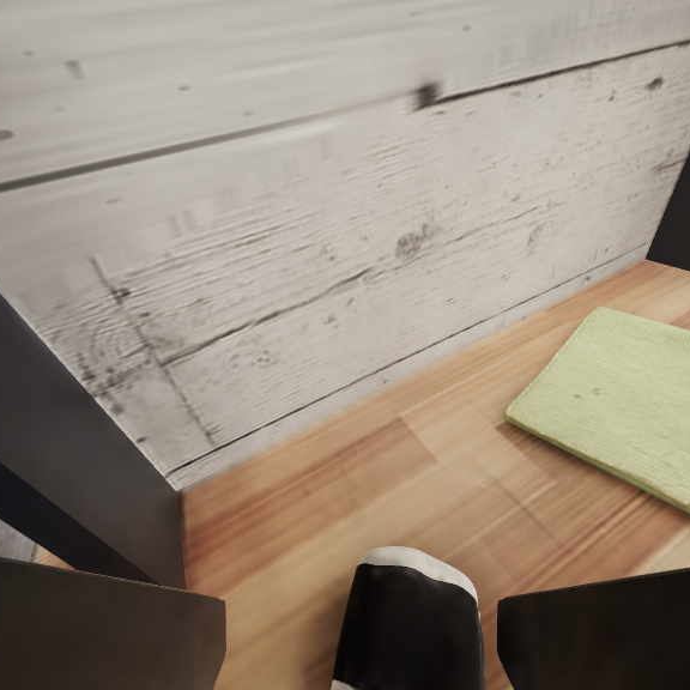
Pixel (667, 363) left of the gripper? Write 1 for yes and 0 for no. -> 0
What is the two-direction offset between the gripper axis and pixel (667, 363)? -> 144 millimetres right, 46 millimetres up
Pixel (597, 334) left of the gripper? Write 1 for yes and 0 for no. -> 0
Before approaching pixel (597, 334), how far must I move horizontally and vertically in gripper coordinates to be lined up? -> 128 millimetres right, 59 millimetres up
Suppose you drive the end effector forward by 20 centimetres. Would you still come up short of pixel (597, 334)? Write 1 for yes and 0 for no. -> 0
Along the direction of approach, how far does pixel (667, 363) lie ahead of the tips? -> 86 millimetres
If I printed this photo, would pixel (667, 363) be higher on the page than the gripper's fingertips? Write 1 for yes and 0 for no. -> 1
